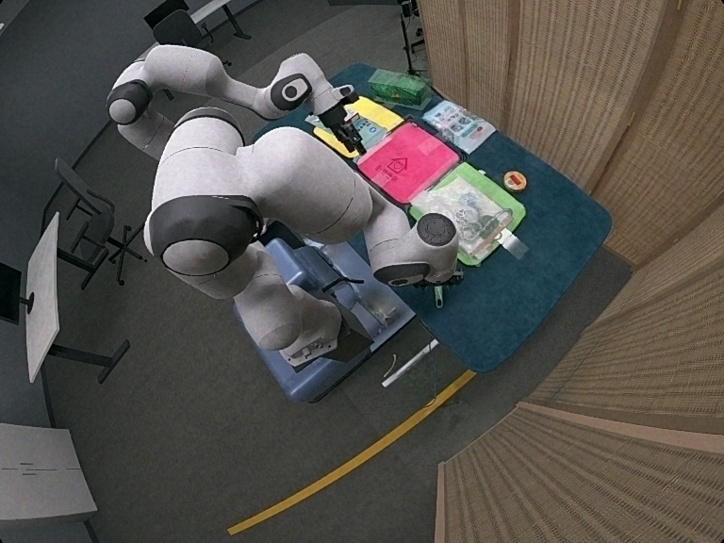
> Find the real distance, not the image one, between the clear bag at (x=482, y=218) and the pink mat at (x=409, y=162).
That's roughly 34.1 cm.
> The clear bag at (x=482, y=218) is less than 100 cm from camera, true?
Yes
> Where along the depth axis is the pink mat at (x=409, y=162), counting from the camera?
103.3 cm.
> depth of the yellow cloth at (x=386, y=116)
About 114.1 cm.
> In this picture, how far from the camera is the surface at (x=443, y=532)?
Depth: 56.8 cm.
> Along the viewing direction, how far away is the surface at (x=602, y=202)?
I'd say 112.8 cm.
